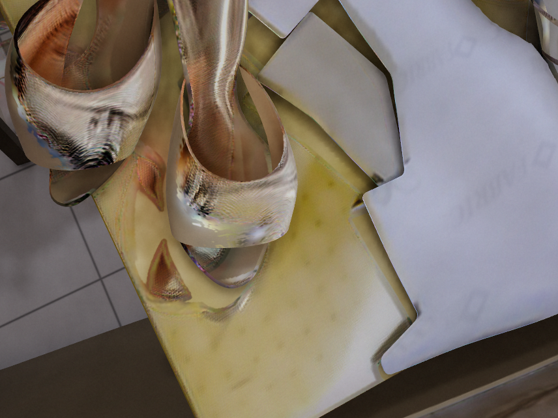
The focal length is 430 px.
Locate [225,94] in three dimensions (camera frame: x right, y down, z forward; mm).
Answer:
(-42, -89, 333)

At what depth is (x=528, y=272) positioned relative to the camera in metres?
0.38

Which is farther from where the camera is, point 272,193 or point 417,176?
point 417,176

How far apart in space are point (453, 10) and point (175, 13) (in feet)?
0.75

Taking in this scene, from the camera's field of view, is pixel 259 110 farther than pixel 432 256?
No

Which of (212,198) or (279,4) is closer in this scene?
(212,198)

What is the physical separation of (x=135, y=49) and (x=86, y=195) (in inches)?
4.79

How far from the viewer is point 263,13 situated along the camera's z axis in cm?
34.8

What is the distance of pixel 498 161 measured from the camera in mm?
368

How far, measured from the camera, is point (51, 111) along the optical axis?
11.49 inches

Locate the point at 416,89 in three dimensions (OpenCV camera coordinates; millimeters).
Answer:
(114, -100, 359)

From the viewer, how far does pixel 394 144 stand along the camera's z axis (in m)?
0.37

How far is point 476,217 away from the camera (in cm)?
37.2

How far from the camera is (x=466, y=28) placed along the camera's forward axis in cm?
36.3

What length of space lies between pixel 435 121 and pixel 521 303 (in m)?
0.18

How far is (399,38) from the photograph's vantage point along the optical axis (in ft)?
1.16

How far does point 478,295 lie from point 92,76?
14.71 inches
